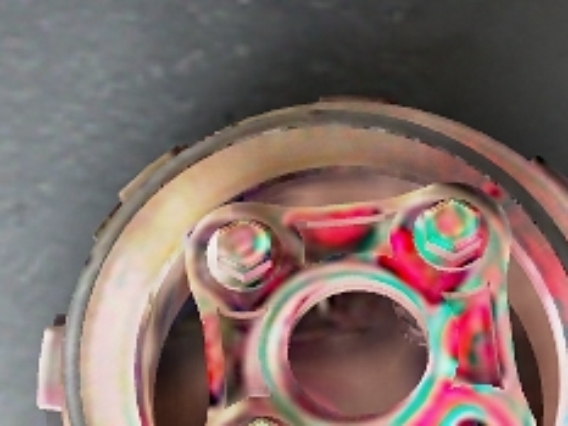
The segment joining the clutch pressure plate assembly at (247,356) and the spot at (401,232) has a length of 3 cm.
From the viewpoint of this photo, the clutch pressure plate assembly at (247,356) is 30 cm away.
Of the spot at (391,15) and the spot at (430,412), the camera is farther from the spot at (391,15).
The spot at (401,232) is at a depth of 30 cm.
The range from the camera to the spot at (481,422) is 29 cm.
